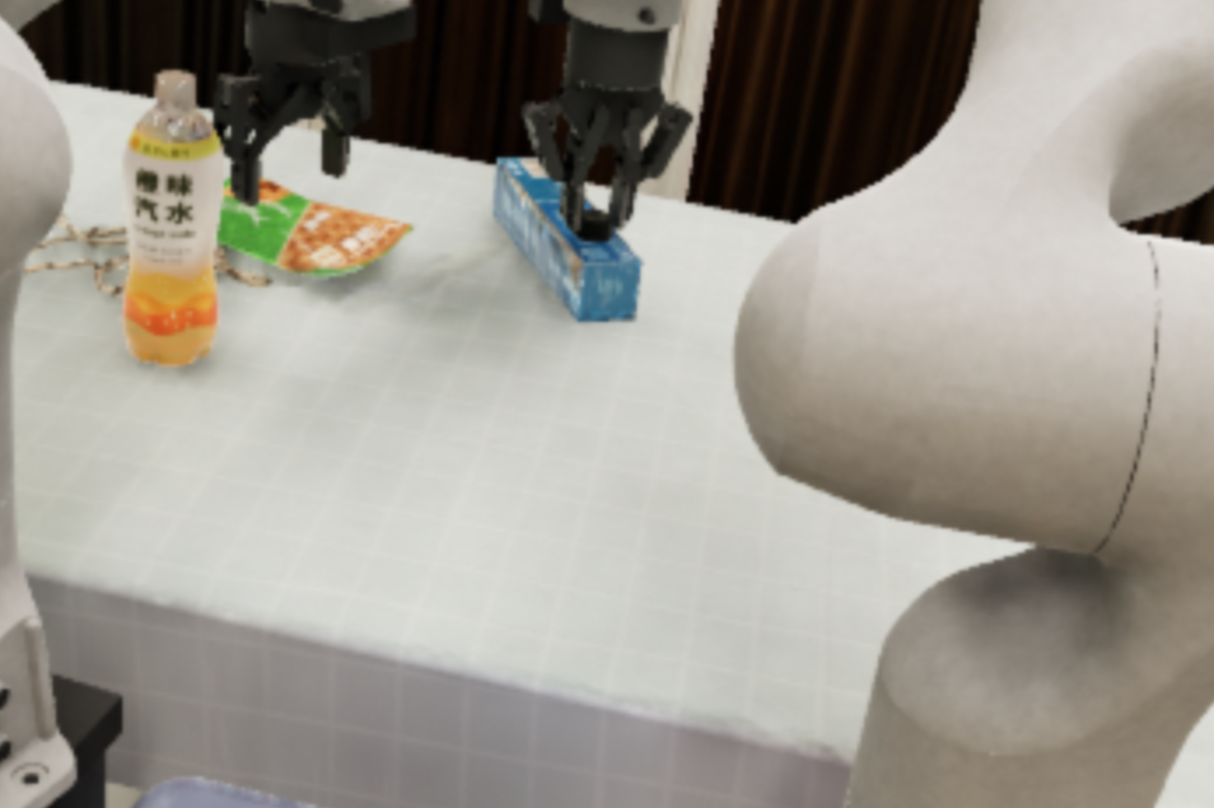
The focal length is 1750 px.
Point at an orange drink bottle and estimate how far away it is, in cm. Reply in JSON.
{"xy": [173, 285], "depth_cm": 118.4}
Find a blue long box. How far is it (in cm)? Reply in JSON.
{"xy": [533, 229], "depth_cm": 142.0}
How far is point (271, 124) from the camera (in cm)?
130.5
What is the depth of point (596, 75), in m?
1.282
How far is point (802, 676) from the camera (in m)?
0.998
